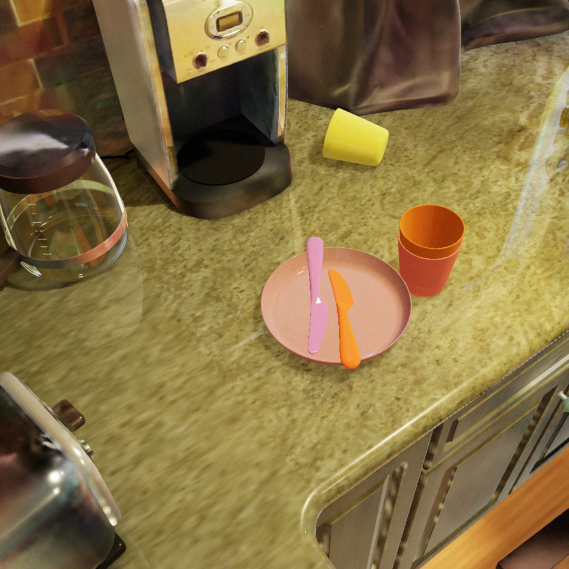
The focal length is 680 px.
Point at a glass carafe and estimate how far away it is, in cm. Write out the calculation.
Location: (68, 245)
Endpoints: (6, 240), (121, 197)
Apparent size = √((121 − 6)² + (240 − 197)²) = 123 px
Actual size ≈ 15.2 cm
Distance from the camera = focal length × actual size / apparent size = 680 × 15.2 / 123 = 84.0 cm
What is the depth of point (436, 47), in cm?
112.1
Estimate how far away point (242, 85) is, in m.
1.04
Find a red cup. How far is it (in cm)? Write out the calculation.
Location: (421, 269)
Endpoints: (398, 261), (451, 269)
Apparent size = √((451 − 398)² + (269 − 261)²) = 54 px
Actual size ≈ 6.4 cm
Distance from the camera = focal length × actual size / apparent size = 680 × 6.4 / 54 = 80.6 cm
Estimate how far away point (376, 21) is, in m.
1.07
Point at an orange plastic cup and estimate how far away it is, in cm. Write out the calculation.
Location: (444, 224)
Endpoints: (399, 231), (465, 231)
Apparent size = 465 − 399 = 66 px
Actual size ≈ 7.7 cm
Distance from the camera = focal length × actual size / apparent size = 680 × 7.7 / 66 = 79.3 cm
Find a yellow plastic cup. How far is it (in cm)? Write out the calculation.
Location: (354, 141)
Endpoints: (327, 131), (384, 150)
Apparent size = √((384 − 327)² + (150 − 131)²) = 60 px
Actual size ≈ 9.2 cm
Distance from the camera = focal length × actual size / apparent size = 680 × 9.2 / 60 = 104.3 cm
